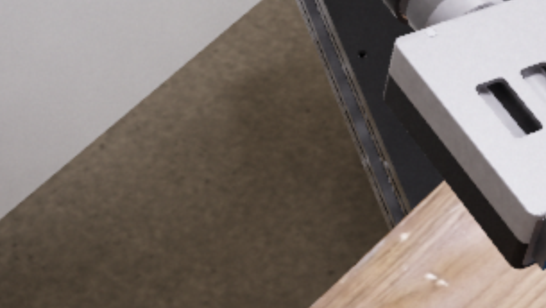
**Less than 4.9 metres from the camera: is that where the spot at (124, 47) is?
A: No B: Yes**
B

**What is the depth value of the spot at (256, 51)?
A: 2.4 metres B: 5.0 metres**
A

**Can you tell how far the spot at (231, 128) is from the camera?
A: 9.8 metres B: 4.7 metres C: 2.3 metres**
C

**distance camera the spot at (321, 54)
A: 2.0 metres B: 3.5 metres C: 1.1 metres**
A

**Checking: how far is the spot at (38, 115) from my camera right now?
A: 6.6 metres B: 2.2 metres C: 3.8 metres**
B

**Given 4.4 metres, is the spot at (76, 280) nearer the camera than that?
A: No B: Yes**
B

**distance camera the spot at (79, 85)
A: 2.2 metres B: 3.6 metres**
A

